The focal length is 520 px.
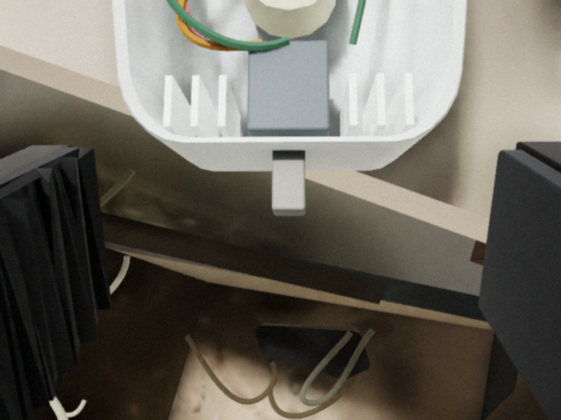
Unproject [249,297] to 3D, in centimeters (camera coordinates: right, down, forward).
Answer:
(-3.6, 10.0, 59.0)

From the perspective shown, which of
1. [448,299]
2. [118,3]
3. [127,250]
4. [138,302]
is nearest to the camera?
[118,3]

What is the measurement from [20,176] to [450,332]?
57.6 centimetres

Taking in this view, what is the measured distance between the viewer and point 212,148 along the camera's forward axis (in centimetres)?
7.7

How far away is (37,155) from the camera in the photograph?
7.4 cm

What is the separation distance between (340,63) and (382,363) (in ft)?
1.740

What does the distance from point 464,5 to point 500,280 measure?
0.039m

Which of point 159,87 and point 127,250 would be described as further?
point 127,250

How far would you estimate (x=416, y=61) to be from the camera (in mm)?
86

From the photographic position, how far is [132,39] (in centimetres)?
7.4

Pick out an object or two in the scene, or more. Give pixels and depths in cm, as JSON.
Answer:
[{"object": "thin wire", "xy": [203, 30], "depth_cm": 7.5}]

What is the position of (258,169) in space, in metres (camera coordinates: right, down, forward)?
(-0.004, -0.007, 0.093)

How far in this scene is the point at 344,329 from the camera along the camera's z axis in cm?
43.1

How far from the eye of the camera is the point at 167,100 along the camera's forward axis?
7.5 centimetres

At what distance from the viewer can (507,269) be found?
0.074m

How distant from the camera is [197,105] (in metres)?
0.075

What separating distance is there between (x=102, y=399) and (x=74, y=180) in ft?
1.366

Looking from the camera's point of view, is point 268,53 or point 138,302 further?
point 138,302
